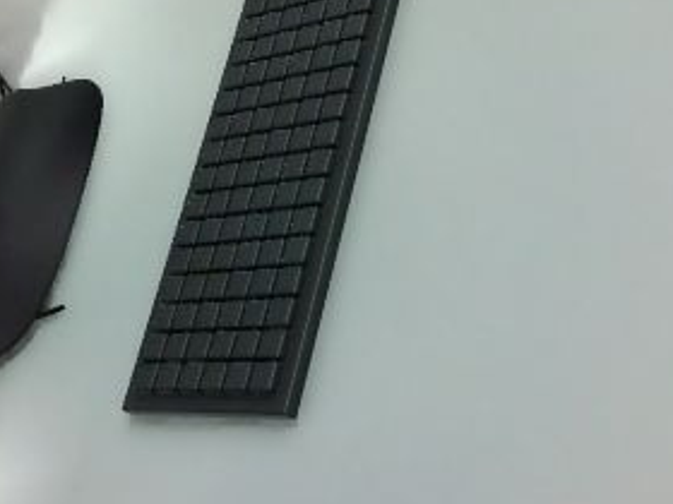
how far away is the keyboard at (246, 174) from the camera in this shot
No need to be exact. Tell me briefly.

The range from the camera to the keyboard at (246, 174) is 79 cm.

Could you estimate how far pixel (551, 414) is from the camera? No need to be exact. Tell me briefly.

From the lens, pixel (551, 414) is about 60 cm away.

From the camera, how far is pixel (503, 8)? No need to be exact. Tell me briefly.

Pixel (503, 8) appears at a camera distance of 74 cm.

